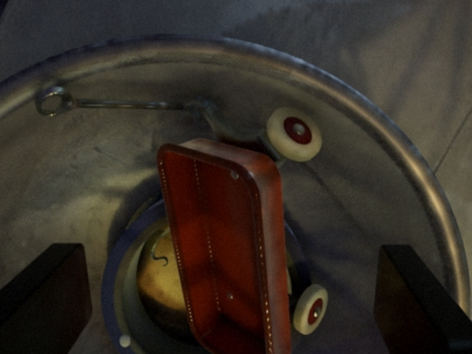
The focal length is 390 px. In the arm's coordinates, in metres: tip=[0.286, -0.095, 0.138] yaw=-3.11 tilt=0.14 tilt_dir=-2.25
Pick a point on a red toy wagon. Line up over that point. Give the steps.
Red toy wagon: at (216, 267)
Spot straight below the gripper: (231, 213)
Error right in the picture ≈ -0.007 m
Error up in the picture ≈ -0.030 m
Picture right, in the arm's axes = (cos(yaw), sin(yaw)) = (cos(-3.11), sin(-3.11)) = (-1.000, -0.032)
Picture up, in the arm's axes = (-sin(yaw), cos(yaw)) = (0.032, -1.000)
Move = error right × picture right + error up × picture up = -0.007 × (-1.000, -0.032) + (-0.030) × (0.032, -1.000) = (0.006, 0.030) m
Goal = tip + move = (0.286, -0.095) + (0.006, 0.030) = (0.292, -0.065) m
Length of the move = √(0.006² + 0.030²) = 0.031 m
Lined up to begin with (within 0.02 m)? 0.031 ≥ 0.02, so no
